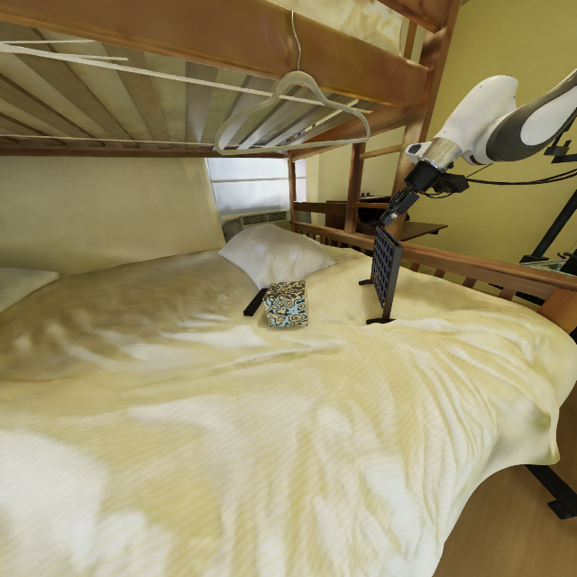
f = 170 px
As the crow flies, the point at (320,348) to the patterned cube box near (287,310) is 0.15 meters.
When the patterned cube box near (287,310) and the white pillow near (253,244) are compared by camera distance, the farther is the white pillow.
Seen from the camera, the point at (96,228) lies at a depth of 1.09 meters.
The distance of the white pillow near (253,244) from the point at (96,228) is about 1.11 meters.
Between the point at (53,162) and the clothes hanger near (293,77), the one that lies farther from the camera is the point at (53,162).
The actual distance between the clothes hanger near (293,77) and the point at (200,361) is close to 0.73 meters.
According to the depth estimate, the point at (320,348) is 0.44 meters from the camera.
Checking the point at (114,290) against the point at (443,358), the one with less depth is the point at (443,358).
